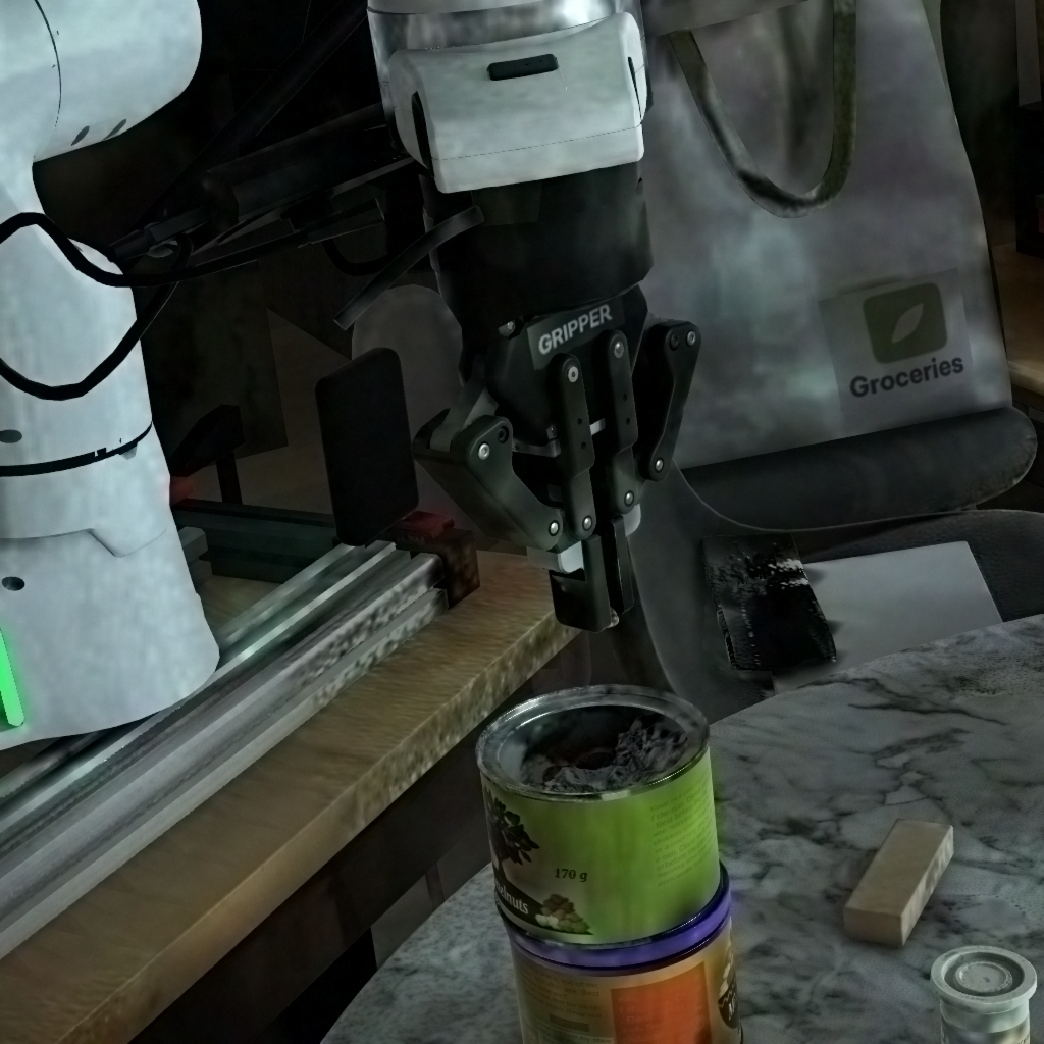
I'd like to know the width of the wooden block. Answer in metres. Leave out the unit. 0.029
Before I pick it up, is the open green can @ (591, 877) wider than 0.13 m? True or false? false
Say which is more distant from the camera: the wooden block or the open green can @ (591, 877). wooden block
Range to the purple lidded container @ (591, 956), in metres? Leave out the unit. 0.775
